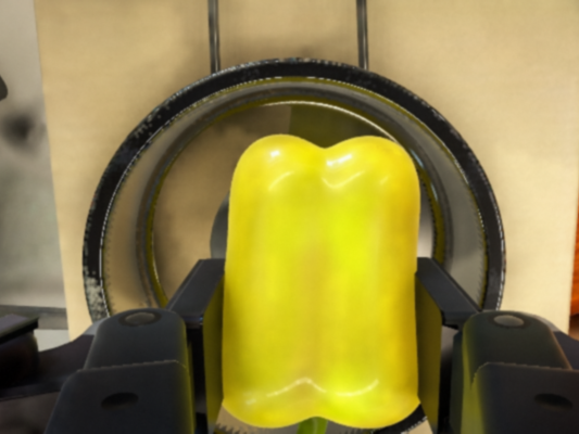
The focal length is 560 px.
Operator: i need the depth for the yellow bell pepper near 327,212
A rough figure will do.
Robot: 10 cm
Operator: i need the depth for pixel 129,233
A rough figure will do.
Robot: 15 cm
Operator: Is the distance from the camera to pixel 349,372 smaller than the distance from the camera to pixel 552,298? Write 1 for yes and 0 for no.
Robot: 1
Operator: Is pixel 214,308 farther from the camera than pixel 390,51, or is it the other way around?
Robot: Pixel 390,51
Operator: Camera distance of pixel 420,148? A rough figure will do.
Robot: 15 cm
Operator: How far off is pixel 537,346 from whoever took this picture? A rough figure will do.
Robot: 7 cm
